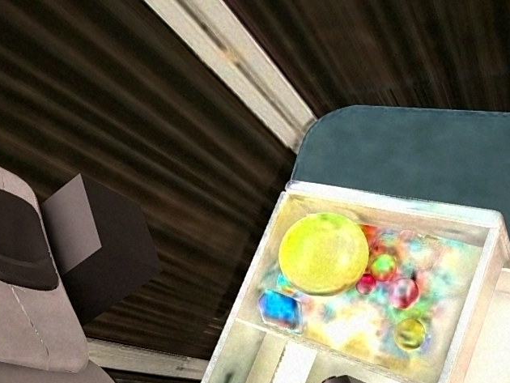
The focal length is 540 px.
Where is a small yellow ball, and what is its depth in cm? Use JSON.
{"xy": [410, 340], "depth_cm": 28.0}
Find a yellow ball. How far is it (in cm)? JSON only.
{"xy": [312, 265], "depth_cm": 27.7}
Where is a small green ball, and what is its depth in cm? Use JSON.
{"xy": [385, 266], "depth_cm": 29.8}
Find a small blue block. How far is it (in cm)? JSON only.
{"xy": [271, 308], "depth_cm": 31.6}
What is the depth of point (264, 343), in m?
0.35
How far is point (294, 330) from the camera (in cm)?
30.8
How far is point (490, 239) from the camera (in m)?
0.26
